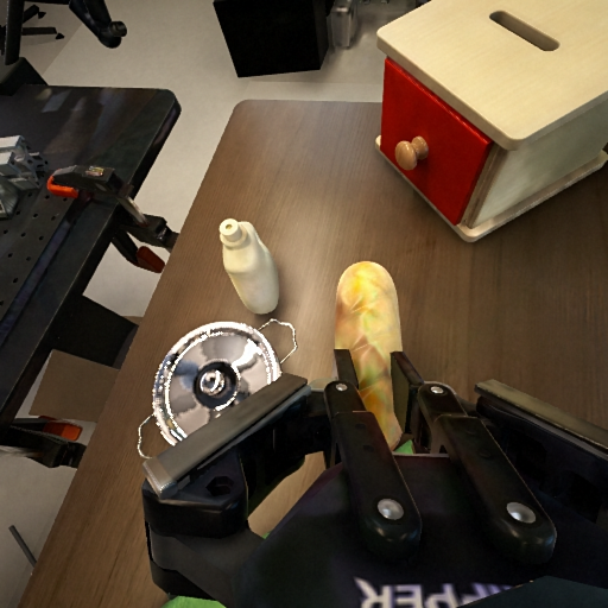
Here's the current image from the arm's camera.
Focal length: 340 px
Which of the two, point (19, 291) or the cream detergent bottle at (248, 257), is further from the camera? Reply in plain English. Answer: It's point (19, 291).
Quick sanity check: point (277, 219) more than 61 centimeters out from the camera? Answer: no
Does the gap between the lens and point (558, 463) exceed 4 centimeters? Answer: yes
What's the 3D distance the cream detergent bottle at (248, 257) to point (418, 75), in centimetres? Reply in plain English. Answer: Straight line: 17.7 centimeters.
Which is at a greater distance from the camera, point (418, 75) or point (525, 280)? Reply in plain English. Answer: Point (525, 280), I'd say.
